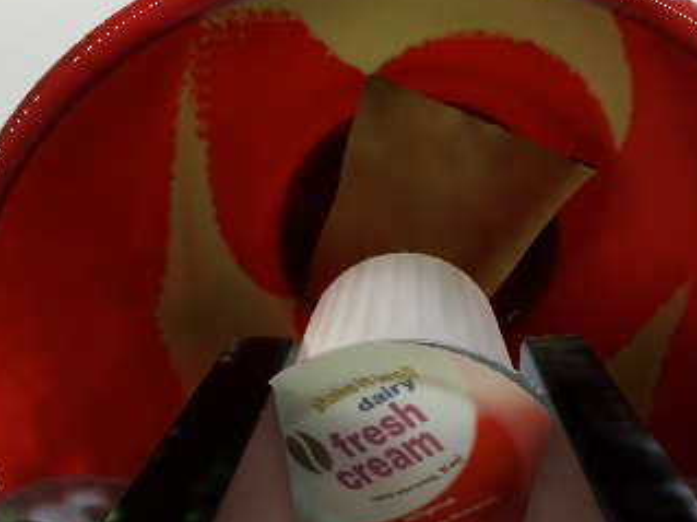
| nearer to lens (the surface at (571, 84) / the surface at (639, 226)) | the surface at (571, 84) |
| viewer distance to the surface at (77, 31) | 5.9 inches |
| distance camera to the surface at (669, 444) | 3.0 inches |
